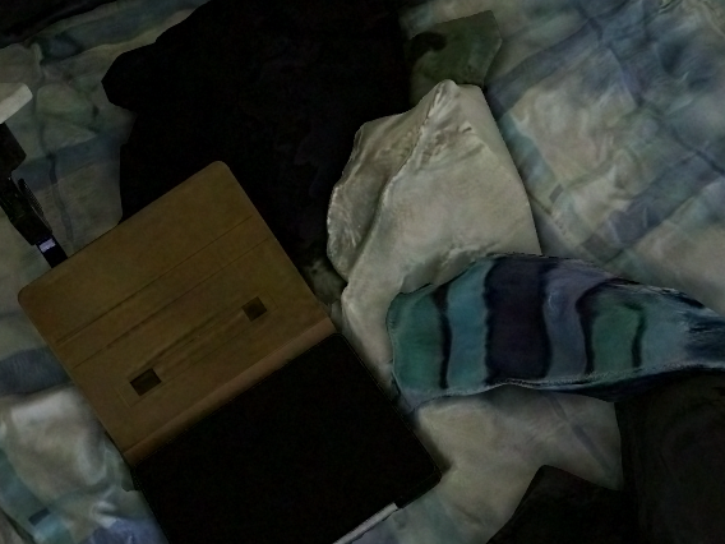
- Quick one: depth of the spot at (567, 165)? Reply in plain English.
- Maybe 1.34 metres.
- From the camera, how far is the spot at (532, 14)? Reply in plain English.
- Looks like 1.45 metres.
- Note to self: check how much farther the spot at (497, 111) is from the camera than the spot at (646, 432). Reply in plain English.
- Roughly 0.26 metres.
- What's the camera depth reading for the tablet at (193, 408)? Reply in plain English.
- Roughly 1.33 metres from the viewpoint.
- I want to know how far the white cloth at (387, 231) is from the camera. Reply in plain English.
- Roughly 1.31 metres from the viewpoint.
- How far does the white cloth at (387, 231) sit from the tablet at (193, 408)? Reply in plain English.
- Straight line: 0.30 metres.
